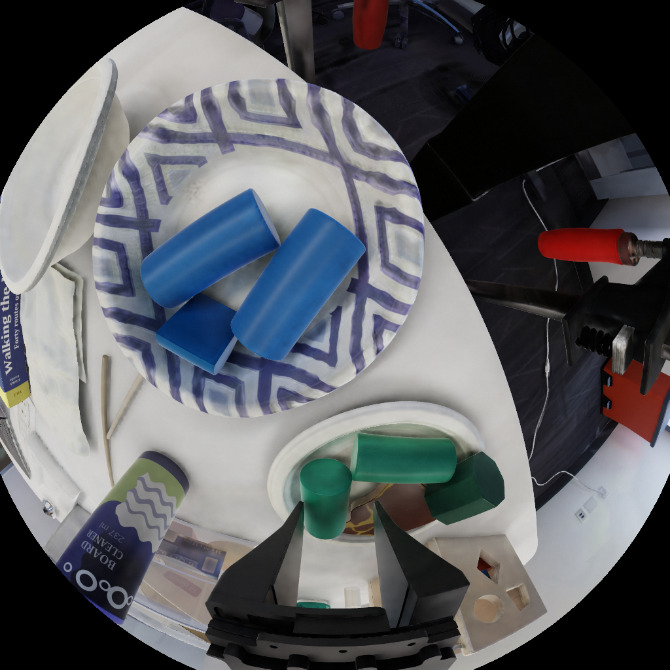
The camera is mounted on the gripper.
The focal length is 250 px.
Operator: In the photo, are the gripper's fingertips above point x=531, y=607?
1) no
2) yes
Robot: 2) yes
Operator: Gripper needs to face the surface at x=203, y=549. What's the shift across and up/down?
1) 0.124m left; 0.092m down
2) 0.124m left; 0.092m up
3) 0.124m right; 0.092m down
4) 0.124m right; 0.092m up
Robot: 1) 0.124m left; 0.092m down
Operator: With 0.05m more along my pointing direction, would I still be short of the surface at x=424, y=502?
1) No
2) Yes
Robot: 1) No
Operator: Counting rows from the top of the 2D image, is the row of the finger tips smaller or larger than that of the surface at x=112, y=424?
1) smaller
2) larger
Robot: 2) larger
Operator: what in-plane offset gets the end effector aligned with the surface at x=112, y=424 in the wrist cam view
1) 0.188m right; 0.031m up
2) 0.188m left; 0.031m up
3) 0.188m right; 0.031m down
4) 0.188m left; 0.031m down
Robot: 2) 0.188m left; 0.031m up
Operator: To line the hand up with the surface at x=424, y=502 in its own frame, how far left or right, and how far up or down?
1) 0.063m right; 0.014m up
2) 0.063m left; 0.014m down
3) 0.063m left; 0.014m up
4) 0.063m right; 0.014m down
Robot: 4) 0.063m right; 0.014m down
